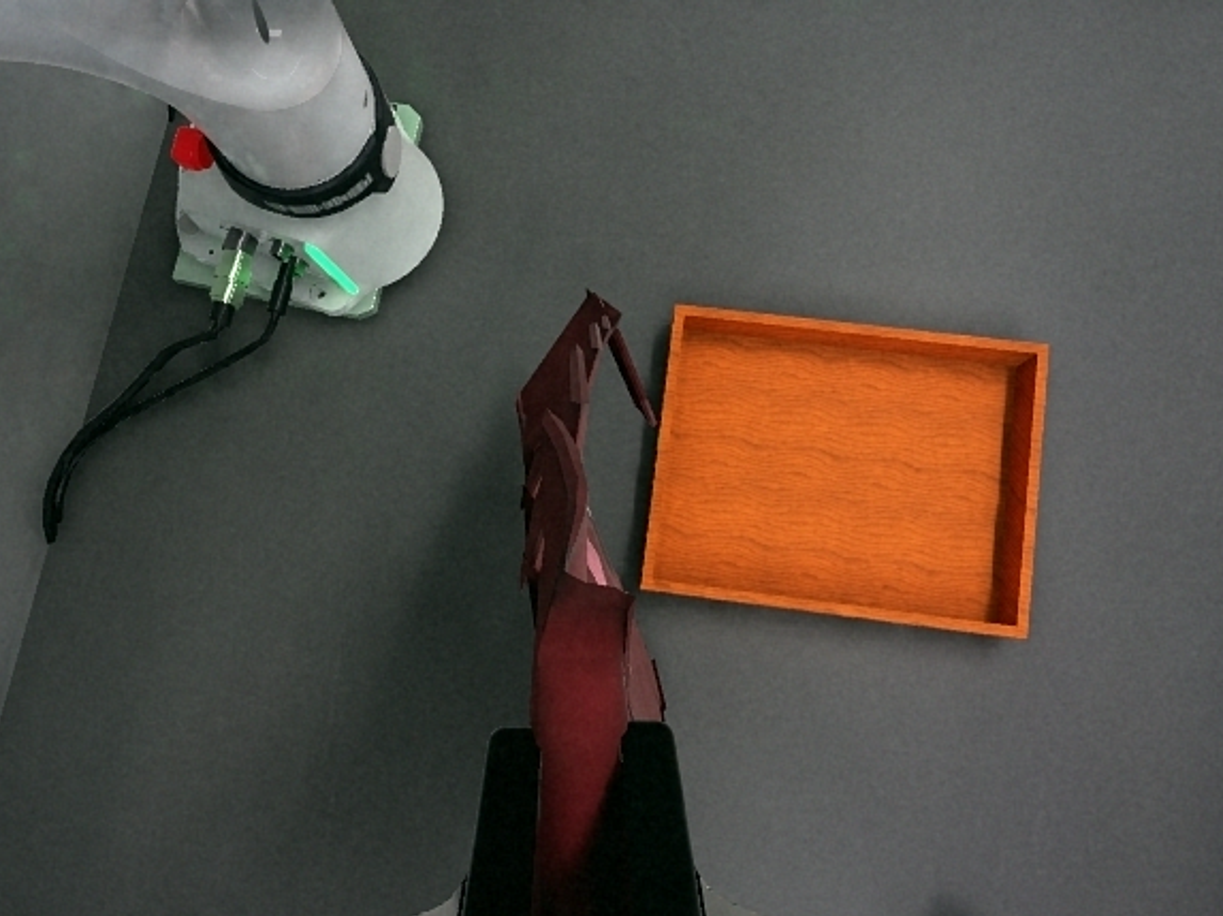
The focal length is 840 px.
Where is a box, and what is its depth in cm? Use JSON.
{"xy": [933, 539], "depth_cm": 66.3}
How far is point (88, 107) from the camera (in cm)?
66.7
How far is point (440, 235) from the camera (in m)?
0.715
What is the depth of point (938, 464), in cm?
66.9
